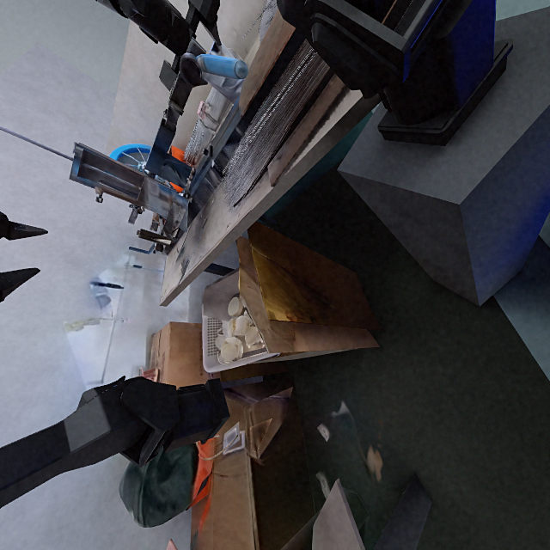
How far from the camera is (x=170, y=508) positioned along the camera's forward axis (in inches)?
20.21

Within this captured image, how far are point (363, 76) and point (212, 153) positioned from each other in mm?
465

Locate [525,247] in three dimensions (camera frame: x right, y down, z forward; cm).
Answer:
(49.7, -5.4, 38.4)

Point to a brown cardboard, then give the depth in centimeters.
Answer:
[300,290], 50.3 centimeters

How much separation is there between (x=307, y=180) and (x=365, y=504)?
1575 millimetres

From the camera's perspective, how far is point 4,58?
102.5 cm

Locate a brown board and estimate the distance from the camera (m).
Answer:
(297, 133), 0.309 m

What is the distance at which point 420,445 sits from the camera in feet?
2.033

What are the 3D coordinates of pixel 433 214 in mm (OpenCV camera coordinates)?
(158, -60, 193)

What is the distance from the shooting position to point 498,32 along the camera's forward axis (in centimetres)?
15.6

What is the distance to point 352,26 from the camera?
11.0cm

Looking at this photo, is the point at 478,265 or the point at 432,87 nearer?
the point at 432,87

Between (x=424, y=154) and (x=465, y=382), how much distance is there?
28.98 inches

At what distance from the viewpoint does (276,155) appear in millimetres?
344

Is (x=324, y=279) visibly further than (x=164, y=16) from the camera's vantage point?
Yes

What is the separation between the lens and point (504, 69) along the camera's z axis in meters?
0.146

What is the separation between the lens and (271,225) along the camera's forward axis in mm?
1424

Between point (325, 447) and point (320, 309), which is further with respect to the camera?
point (325, 447)

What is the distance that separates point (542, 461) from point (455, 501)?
0.248 m
